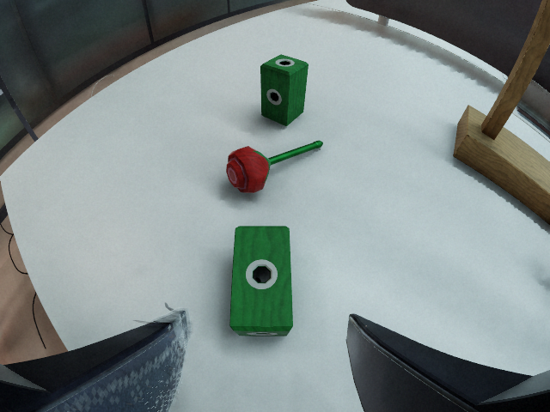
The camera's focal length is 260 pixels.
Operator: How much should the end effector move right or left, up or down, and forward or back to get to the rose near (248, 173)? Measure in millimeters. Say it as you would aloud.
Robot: thirteen millimetres to the left; fifty-two millimetres up; eighty-five millimetres forward
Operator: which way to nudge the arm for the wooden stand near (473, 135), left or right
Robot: right
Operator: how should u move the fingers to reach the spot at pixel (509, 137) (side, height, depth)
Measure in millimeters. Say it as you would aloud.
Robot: two hundred forty-nine millimetres to the right; one hundred millimetres up; one hundred twenty-four millimetres forward
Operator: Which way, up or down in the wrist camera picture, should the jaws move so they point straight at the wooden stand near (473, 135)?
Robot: up
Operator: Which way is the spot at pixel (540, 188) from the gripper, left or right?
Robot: right
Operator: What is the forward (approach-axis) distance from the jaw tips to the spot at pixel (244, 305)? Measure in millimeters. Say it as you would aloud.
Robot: thirty-two millimetres
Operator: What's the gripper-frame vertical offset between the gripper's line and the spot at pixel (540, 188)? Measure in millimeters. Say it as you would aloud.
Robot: forty-nine millimetres up
